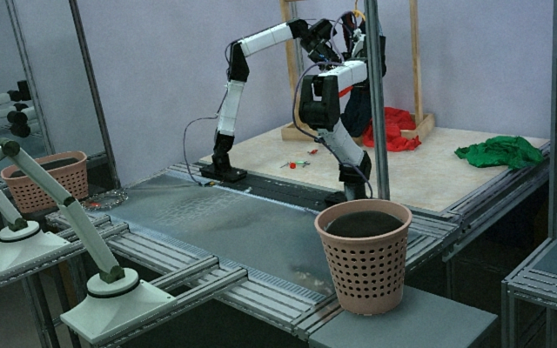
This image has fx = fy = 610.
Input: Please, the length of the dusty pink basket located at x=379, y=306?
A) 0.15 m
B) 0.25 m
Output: B) 0.25 m
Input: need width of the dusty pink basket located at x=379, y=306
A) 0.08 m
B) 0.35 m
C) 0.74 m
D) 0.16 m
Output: D) 0.16 m
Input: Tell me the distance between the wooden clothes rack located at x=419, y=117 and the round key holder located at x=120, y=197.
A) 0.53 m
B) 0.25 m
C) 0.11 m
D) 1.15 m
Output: D) 1.15 m
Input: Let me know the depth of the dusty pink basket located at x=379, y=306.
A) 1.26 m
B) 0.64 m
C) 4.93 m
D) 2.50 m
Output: A) 1.26 m
